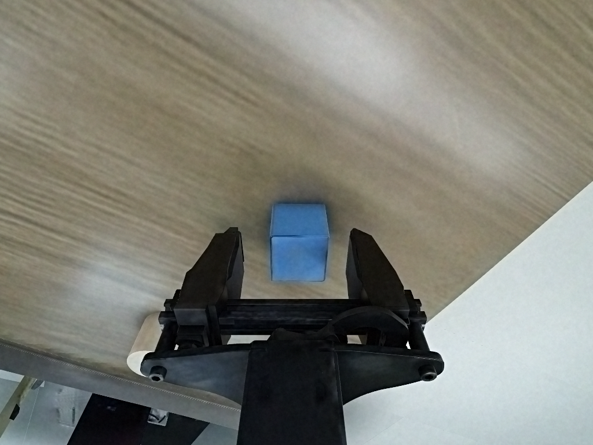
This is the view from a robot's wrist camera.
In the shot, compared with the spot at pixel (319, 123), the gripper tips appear lower.
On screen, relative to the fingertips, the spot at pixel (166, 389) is lower.
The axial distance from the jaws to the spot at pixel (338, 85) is 2.5 centimetres.
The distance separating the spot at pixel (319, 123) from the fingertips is 6.1 centimetres.
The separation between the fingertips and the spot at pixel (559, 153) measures 13.8 centimetres.
